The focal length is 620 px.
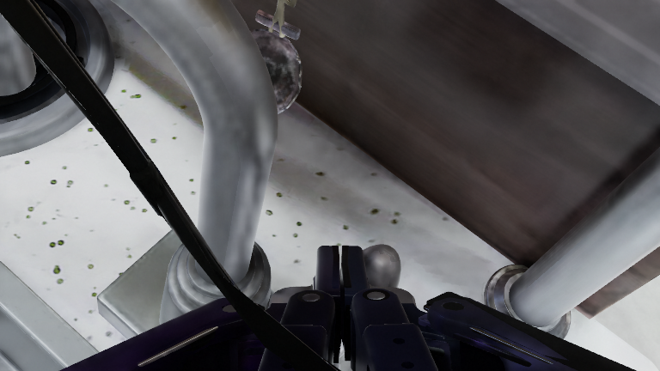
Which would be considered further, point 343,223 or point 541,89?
point 343,223

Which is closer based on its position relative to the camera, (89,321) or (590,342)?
(89,321)

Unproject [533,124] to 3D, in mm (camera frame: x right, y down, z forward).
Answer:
(88, -27, 268)

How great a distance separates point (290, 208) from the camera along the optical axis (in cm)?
32.5

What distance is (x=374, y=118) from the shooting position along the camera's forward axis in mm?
330

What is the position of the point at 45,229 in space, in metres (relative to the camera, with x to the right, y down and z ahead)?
(-0.134, 0.021, 0.292)

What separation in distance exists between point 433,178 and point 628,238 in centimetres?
11.5

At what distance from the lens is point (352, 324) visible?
15.7cm

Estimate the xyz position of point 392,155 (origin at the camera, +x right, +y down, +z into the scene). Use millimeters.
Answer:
(34, -17, 340)

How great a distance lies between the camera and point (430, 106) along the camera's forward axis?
0.30 metres

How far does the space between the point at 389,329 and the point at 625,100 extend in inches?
6.17

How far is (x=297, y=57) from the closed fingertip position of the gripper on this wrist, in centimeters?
10.1

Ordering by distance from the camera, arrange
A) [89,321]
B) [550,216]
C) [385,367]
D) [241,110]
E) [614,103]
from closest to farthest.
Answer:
[385,367] → [241,110] → [614,103] → [89,321] → [550,216]

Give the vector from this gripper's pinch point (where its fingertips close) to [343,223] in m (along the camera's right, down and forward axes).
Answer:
(0.004, -0.010, 0.124)

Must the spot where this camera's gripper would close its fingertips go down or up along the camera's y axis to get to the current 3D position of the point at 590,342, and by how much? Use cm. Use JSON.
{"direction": "down", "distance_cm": 5.0}

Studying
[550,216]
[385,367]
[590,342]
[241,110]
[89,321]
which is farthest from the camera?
[590,342]

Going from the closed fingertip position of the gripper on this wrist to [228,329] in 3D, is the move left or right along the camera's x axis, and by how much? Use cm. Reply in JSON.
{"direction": "left", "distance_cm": 2.6}

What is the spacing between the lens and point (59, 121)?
1.037 ft

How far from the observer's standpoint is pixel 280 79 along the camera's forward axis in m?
0.27

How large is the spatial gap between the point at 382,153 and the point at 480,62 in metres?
0.09

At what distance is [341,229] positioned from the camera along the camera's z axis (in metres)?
0.32

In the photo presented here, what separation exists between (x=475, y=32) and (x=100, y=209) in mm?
194

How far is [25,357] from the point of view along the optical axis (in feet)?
0.97

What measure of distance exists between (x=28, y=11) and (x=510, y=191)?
26.5 centimetres

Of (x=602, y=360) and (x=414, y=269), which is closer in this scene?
(x=602, y=360)

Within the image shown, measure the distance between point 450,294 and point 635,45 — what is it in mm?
104

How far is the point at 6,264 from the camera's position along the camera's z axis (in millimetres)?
280
